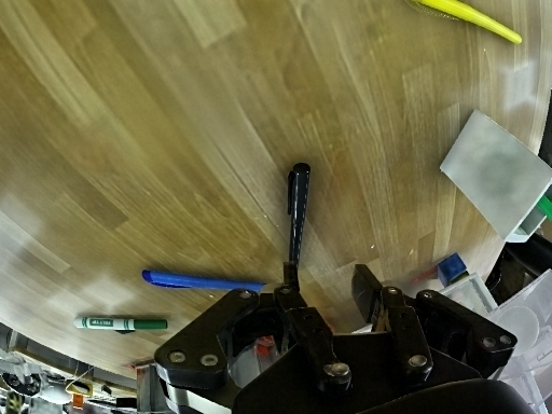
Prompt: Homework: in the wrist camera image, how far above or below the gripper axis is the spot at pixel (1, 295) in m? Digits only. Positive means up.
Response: -0.093

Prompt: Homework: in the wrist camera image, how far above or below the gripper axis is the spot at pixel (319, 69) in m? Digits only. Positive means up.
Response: +0.129

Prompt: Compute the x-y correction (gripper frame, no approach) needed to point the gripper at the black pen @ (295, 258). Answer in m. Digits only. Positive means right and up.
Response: [-0.011, -0.019]

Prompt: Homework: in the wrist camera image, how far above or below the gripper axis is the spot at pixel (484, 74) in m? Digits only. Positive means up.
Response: +0.154

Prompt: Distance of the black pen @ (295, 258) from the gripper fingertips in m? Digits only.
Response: 0.083

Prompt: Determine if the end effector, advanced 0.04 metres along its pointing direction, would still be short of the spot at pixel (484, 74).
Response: no

